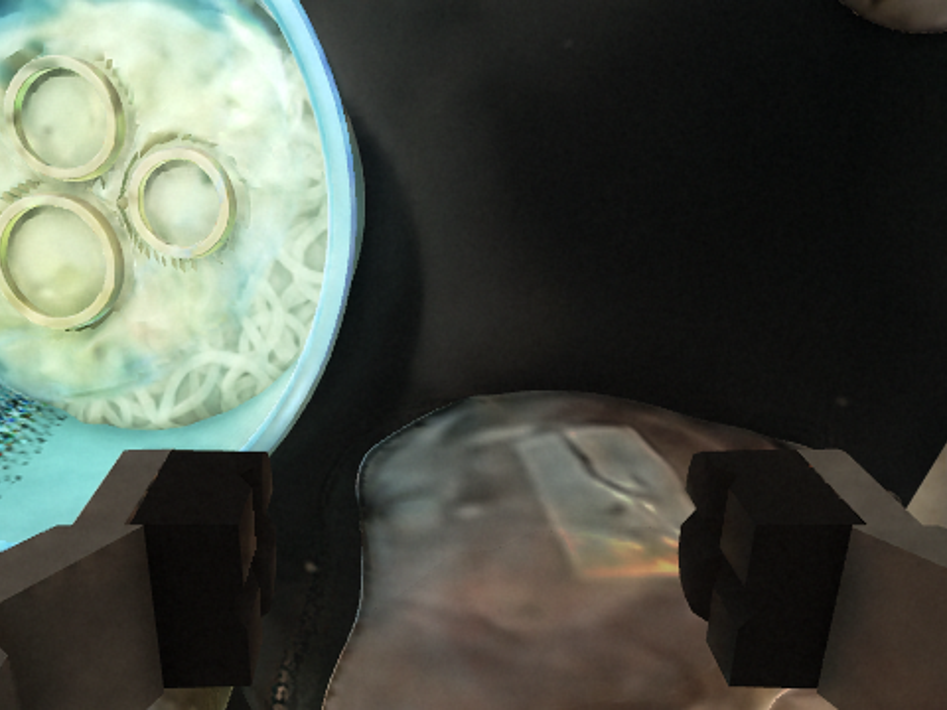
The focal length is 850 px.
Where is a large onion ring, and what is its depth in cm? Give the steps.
Location: (79, 208)
Edge pixels: (7, 209), (108, 310)
Size in pixels = sqrt((108 - 7)^2 + (310 - 209)^2) = 143 px
Real size: about 4.2 cm
Distance from the camera = focal length * real size / size in pixels = 850 * 4.2 / 143 = 25.0 cm
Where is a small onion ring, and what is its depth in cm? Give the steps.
Location: (214, 168)
Edge pixels: (182, 145), (182, 258)
Size in pixels = 258 - 145 = 113 px
Real size: about 3.3 cm
Distance from the camera = focal length * real size / size in pixels = 850 * 3.3 / 113 = 24.8 cm
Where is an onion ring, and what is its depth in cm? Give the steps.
Location: (93, 166)
Edge pixels: (65, 55), (65, 180)
Size in pixels = 180 - 55 = 125 px
Real size: about 3.6 cm
Distance from the camera = focal length * real size / size in pixels = 850 * 3.6 / 125 = 24.5 cm
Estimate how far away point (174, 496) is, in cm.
7.8
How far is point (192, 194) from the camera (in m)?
0.257
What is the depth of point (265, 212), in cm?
25.4
